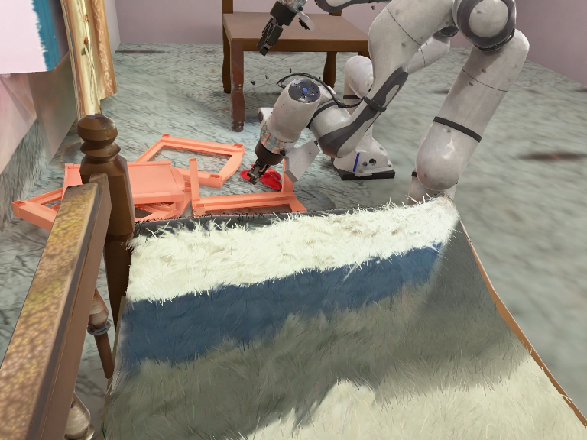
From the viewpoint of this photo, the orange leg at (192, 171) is 1443 millimetres away.
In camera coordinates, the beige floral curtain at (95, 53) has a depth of 1998 millimetres.
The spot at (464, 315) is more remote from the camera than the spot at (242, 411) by 124 millimetres.
